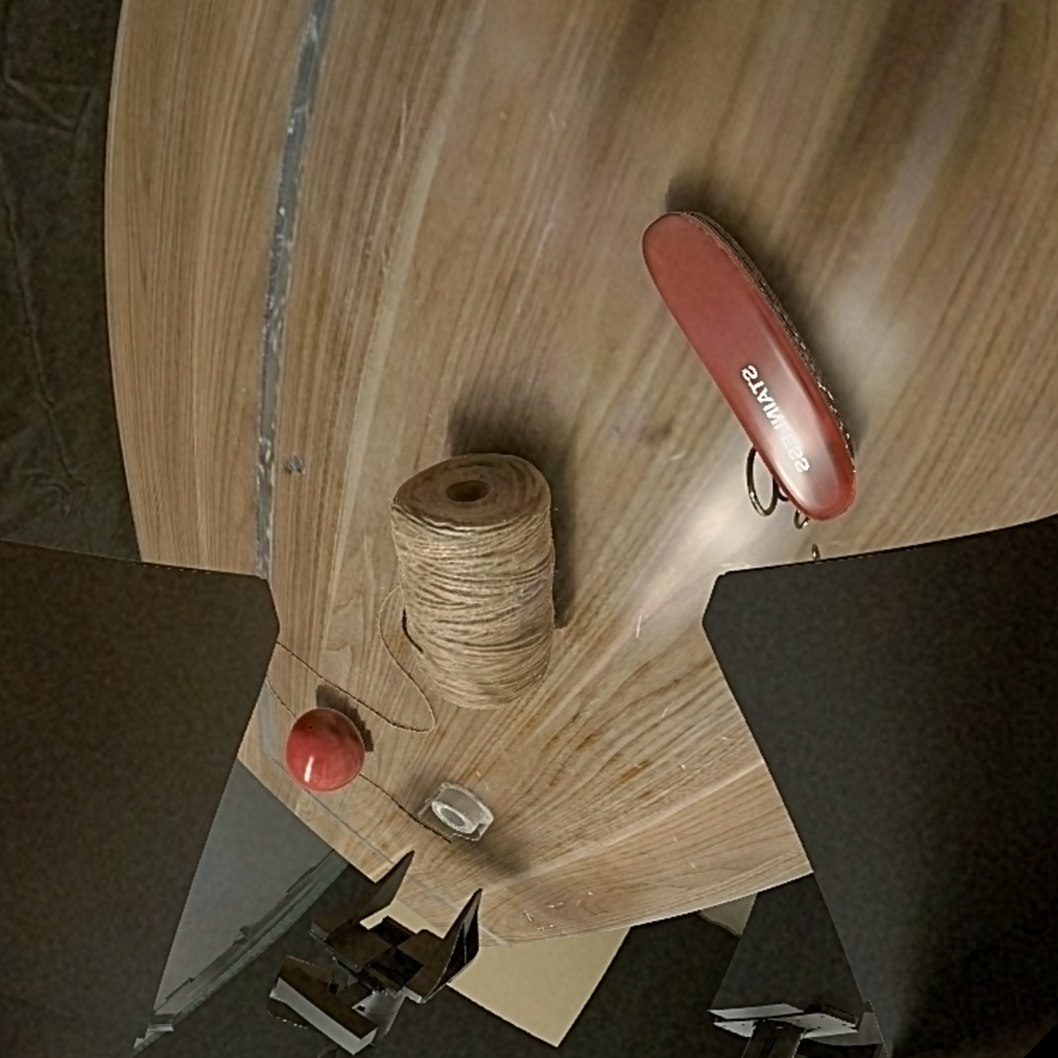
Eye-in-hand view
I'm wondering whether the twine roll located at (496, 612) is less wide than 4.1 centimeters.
no
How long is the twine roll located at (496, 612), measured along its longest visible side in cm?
11.8 centimeters
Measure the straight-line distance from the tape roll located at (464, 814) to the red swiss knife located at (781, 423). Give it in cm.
41.4 centimeters
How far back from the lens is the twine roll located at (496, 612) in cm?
22.3 centimeters
